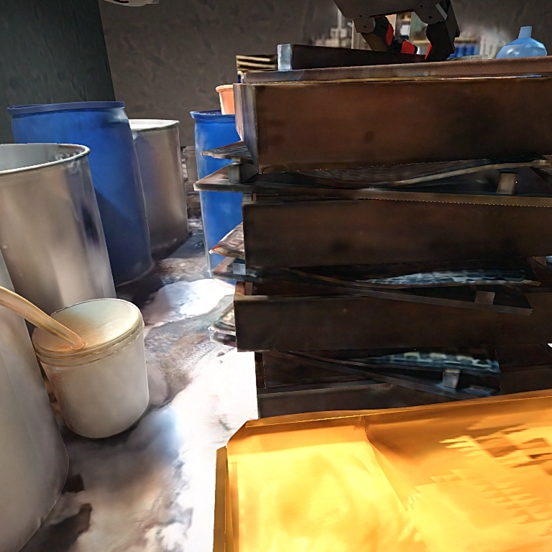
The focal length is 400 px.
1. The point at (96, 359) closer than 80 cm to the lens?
No.
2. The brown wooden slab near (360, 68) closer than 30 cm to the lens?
No.
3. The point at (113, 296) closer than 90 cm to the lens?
No.
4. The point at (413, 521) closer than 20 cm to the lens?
No.
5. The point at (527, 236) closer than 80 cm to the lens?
Yes.
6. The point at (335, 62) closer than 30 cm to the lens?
No.
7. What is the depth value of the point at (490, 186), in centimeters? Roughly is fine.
Around 57 cm.
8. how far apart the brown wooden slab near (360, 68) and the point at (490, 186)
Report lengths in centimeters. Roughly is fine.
Around 26 cm.
